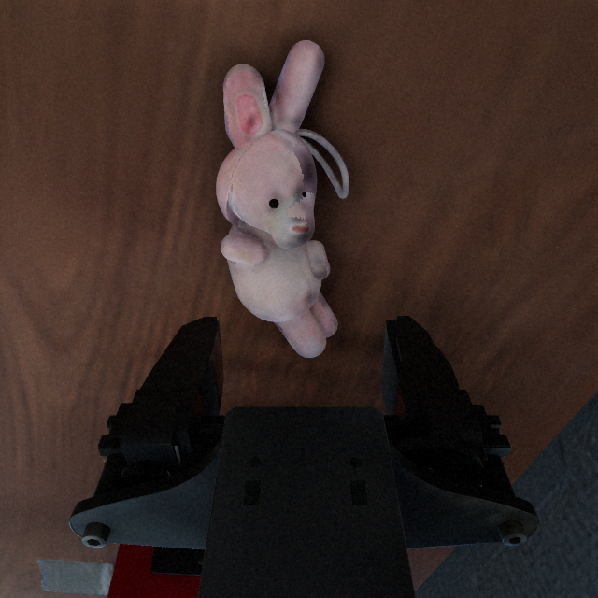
Tell me the depth offset from the surface at (298,112) to the surface at (143,280). Answer in metres. 0.049
Tell me the depth offset from the pink plush rabbit at (278,277) to the surface at (381,286). Answer in metres. 0.040
Tell me the depth offset from the surface at (480,201) to the surface at (70,533). Answer in metres. 0.122
What depth would a depth sensor at the camera report for the surface at (192,22) in metres? 0.152
Guess how far the surface at (274,461) is from the lens. Answer in metres. 0.081
Compute the norm of the vector from the surface at (381,286) to the pink plush rabbit at (278,277). Answer in metres. 0.059
Distance, the surface at (143,280) to the surface at (298,112) in metres? 0.097
